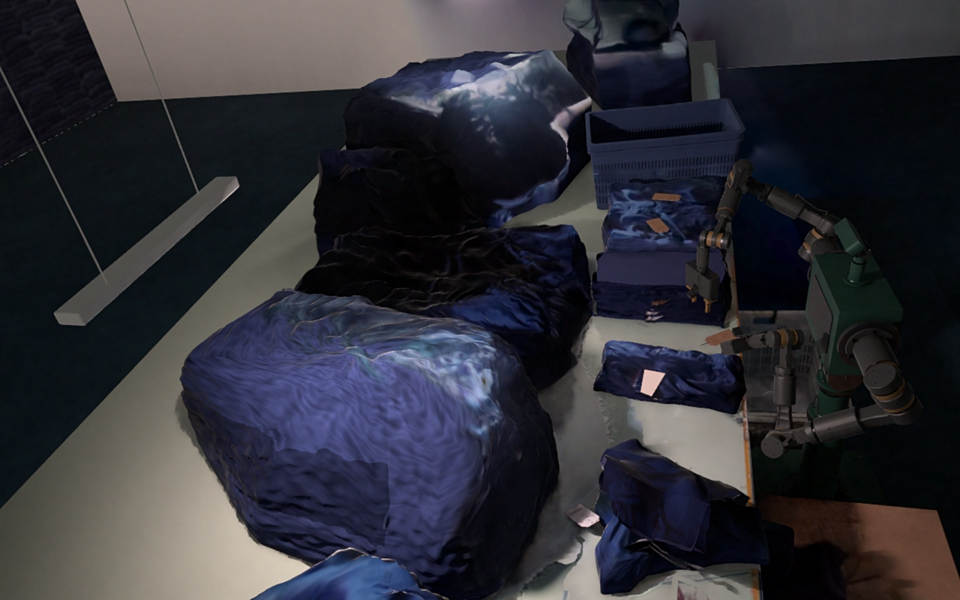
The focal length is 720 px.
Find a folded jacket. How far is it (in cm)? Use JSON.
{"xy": [709, 391], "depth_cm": 245.8}
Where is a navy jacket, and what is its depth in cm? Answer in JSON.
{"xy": [640, 484], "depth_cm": 198.1}
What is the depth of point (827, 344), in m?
2.195
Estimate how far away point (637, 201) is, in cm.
321.9
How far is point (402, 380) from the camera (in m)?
2.104
